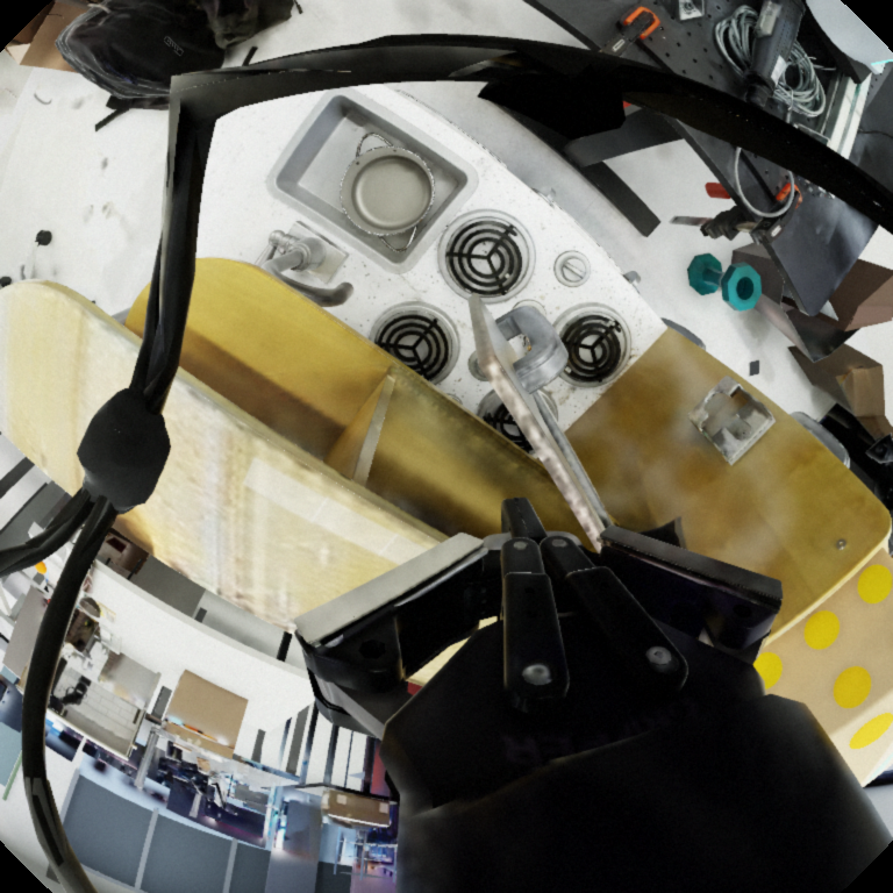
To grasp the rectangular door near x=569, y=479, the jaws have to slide right.
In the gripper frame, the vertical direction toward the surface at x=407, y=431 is down.
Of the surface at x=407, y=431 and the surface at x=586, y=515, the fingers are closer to the surface at x=586, y=515.
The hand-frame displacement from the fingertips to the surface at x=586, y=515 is 5.2 cm to the right, 2.5 cm down and 4.9 cm forward.
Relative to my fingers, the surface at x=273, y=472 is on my left.
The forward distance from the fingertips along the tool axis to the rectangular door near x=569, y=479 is 4.2 cm.
